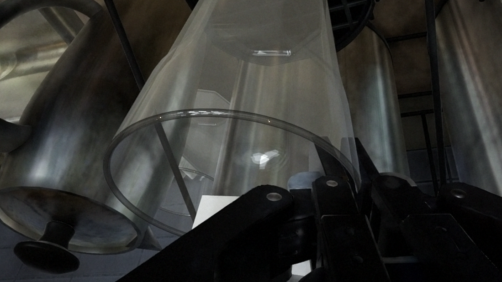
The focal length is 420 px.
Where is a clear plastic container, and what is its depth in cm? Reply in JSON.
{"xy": [264, 64], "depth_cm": 13.5}
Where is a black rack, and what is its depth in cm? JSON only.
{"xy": [434, 75], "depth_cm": 24.4}
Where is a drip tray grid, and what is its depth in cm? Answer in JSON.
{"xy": [350, 23], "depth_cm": 25.4}
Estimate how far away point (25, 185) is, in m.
0.232
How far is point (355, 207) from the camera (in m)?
0.113
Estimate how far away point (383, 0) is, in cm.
36.3
